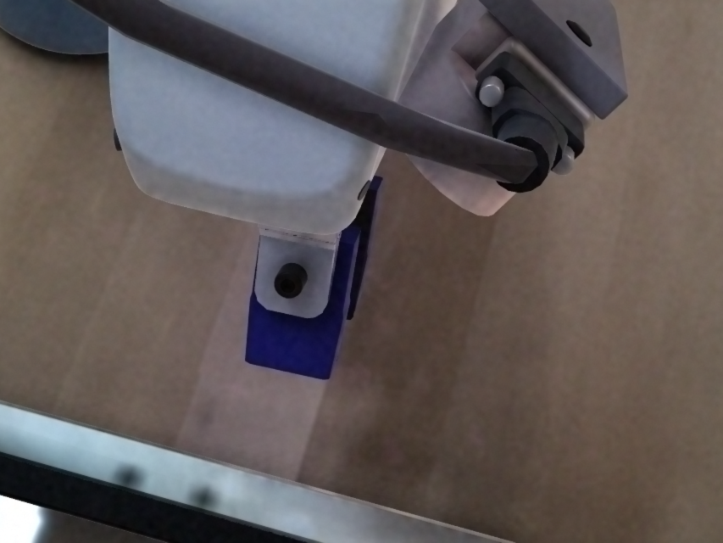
1. What's the distance to the spot at pixel (570, 161) from the camera position? (in centimeters)
18.3 cm
2. Estimate how far from the lens the spot at pixel (369, 85) is. (in centimeters)
16.6 cm
3. Estimate depth: the spot at pixel (178, 165). (in centimeters)
17.4 cm
4. Which one is less deep in the scene, the spot at pixel (294, 534) or the spot at pixel (155, 170)?
The spot at pixel (155, 170)
5. What's the depth to the spot at pixel (262, 493)? (in centimeters)
27.8 cm
6. How far into the scene is the spot at pixel (525, 137), counting from the camera? (in centimeters)
16.4 cm
